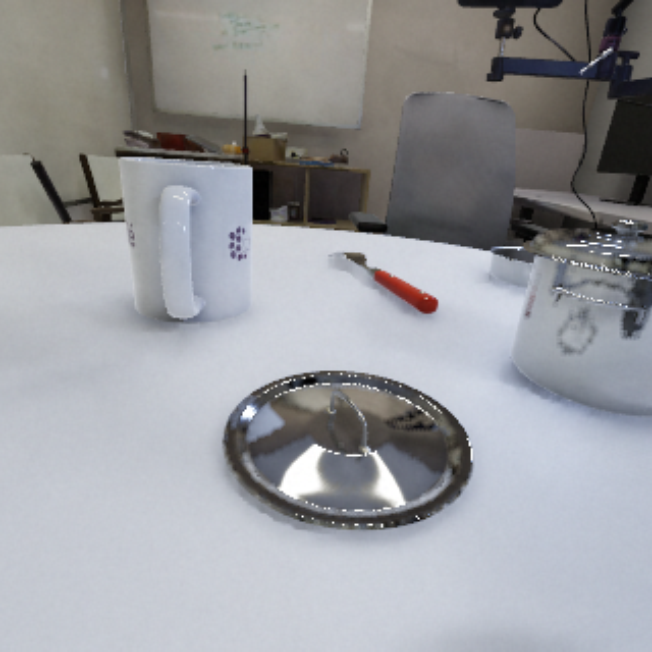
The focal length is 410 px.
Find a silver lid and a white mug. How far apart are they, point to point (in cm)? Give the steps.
Silver lid: pixel (316, 473), depth ≈ 14.8 cm
White mug: pixel (168, 237), depth ≈ 21.2 cm
Gap in the image plane ≈ 12.6 cm
Depth gap = 21.2 − 14.8 = 6.4 cm
Distance = √(gap in the image plane² + depth gap²) = √(12.6² + 6.4²) = 14.1 cm
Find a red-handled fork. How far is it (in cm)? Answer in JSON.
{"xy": [408, 296], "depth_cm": 33.0}
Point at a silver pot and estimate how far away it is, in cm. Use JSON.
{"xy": [563, 318], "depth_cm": 20.4}
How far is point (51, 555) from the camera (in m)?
0.114
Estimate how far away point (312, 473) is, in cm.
14.8
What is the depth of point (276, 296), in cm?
33.5
